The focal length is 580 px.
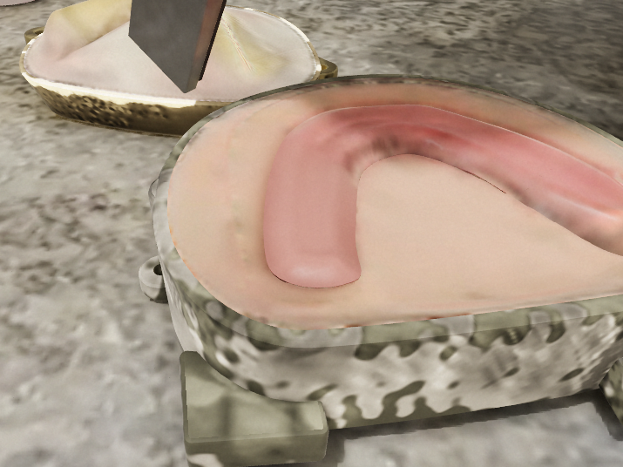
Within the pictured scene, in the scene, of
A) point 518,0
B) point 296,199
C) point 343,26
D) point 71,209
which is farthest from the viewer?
point 518,0

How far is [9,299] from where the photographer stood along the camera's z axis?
143mm

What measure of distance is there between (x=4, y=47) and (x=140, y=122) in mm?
110

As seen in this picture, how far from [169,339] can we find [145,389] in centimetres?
1.4

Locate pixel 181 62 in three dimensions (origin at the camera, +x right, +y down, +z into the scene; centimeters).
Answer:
(-3.2, -4.2, 14.1)

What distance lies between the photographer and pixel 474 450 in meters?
0.121

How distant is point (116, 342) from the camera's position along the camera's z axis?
13.5cm

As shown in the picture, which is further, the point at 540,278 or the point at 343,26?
the point at 343,26

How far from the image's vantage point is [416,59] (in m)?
0.264

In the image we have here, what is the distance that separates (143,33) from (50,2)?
19.8cm

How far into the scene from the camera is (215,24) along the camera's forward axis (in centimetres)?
13.4

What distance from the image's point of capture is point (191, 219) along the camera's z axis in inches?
4.50

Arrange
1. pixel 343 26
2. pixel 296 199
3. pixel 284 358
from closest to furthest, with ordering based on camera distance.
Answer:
pixel 284 358 < pixel 296 199 < pixel 343 26

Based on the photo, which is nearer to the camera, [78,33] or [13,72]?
[78,33]

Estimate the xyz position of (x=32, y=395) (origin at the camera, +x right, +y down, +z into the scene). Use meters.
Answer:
(-0.061, 0.036, 0.123)

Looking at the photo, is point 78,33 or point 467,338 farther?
point 78,33

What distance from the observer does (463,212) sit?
129 mm

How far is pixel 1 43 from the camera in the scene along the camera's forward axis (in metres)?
0.259

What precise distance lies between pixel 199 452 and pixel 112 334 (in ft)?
0.163

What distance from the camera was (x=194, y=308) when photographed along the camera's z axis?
0.100 m

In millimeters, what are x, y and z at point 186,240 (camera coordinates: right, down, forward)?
(-24, 1, 110)

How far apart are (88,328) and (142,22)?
78 mm

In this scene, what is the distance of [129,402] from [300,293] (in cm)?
5.1
